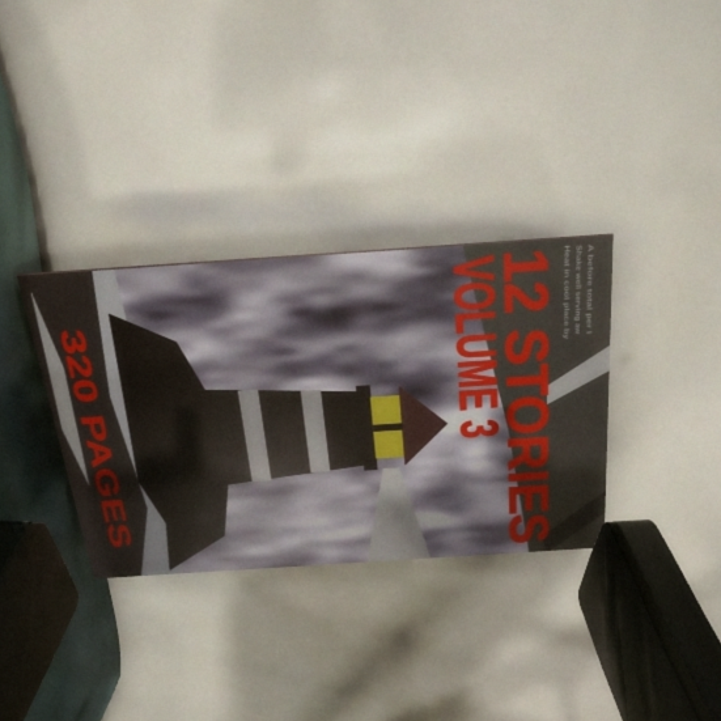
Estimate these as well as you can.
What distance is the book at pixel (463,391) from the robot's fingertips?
Approximately 3.0 inches.
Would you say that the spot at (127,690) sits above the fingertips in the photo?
No.
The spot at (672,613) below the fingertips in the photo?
Yes.
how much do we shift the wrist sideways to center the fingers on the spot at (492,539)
About 1.9 inches to the right.
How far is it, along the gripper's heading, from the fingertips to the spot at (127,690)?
1.8 inches more.
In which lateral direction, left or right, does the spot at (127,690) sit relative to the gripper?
Pretty sure it's left.
